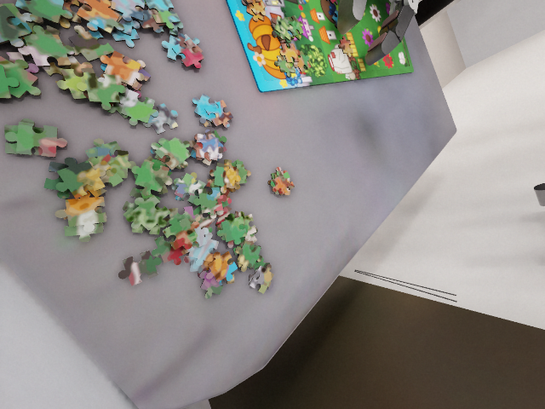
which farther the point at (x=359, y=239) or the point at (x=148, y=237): point at (x=359, y=239)
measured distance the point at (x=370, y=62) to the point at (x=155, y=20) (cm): 33.8
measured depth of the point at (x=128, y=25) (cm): 23.0
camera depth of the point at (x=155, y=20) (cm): 23.9
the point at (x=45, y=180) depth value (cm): 19.3
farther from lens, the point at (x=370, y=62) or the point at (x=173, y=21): point at (x=370, y=62)
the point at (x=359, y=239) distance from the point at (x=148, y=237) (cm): 31.6
